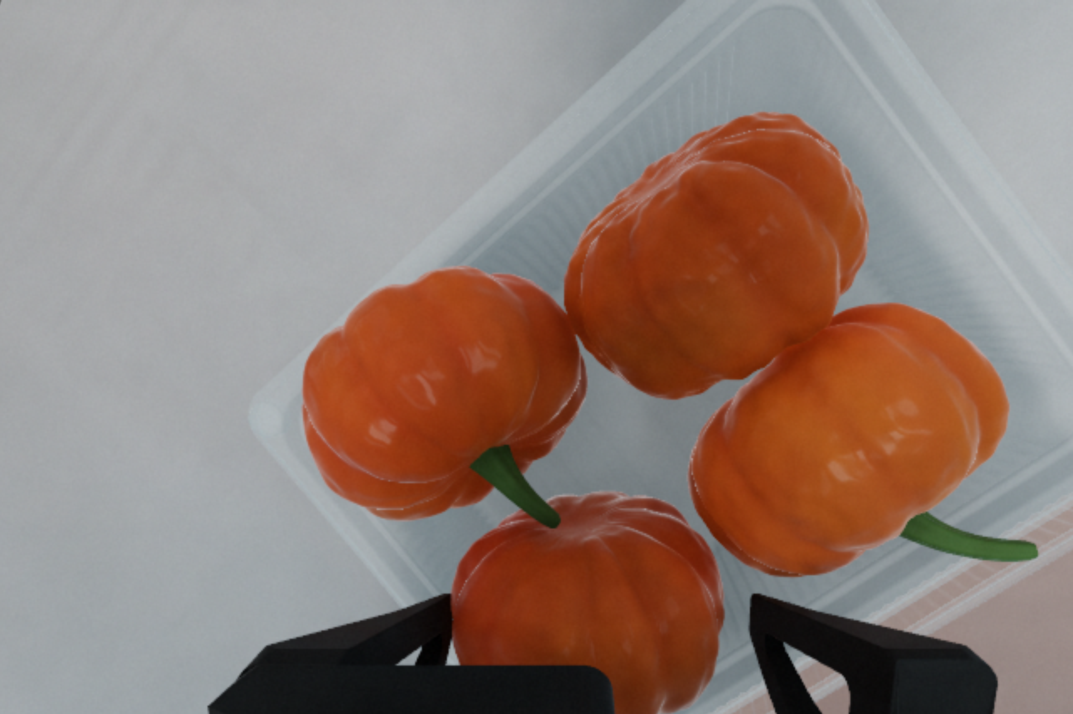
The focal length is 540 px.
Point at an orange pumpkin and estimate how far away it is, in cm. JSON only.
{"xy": [481, 382], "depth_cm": 13.9}
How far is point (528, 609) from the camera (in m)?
0.143
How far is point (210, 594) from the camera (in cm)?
25.2
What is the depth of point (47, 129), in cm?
22.6
